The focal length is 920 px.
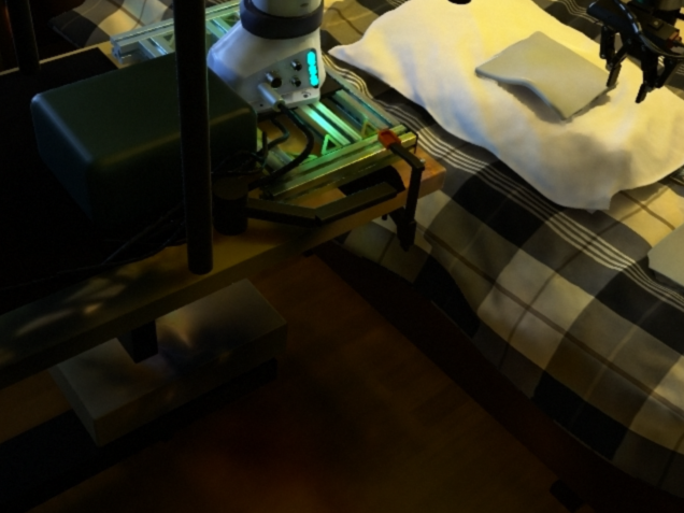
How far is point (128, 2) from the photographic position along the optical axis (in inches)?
82.93

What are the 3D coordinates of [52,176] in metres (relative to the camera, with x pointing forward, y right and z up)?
(1.378, -0.432, 0.119)

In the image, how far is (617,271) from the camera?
56.07 inches

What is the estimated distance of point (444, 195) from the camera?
157.5 centimetres

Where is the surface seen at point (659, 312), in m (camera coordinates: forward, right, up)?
(1.372, 0.472, -0.083)

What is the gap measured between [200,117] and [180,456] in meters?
1.004

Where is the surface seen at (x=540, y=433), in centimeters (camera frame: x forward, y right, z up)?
(158.6, 34.1, -30.5)

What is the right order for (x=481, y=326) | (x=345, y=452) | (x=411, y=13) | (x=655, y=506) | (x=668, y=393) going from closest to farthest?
(x=668, y=393)
(x=655, y=506)
(x=481, y=326)
(x=411, y=13)
(x=345, y=452)

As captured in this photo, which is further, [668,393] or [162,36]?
[162,36]

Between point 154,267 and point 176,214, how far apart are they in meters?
0.109

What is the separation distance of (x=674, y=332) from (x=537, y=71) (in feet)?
1.853

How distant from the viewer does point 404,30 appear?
1.789 metres

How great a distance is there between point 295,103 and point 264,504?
32.06 inches

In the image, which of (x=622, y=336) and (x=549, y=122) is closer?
(x=622, y=336)

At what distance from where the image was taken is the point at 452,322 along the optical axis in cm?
159.1

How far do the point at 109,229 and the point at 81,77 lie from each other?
0.388m

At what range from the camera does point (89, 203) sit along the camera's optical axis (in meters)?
1.266

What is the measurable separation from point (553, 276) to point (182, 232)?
57.8 cm

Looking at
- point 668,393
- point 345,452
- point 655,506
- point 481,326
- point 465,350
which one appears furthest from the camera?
point 345,452

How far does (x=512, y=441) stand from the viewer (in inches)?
77.78

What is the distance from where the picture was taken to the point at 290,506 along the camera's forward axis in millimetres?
1826

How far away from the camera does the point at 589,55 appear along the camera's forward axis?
5.777 feet

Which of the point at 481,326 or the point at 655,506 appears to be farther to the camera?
the point at 481,326
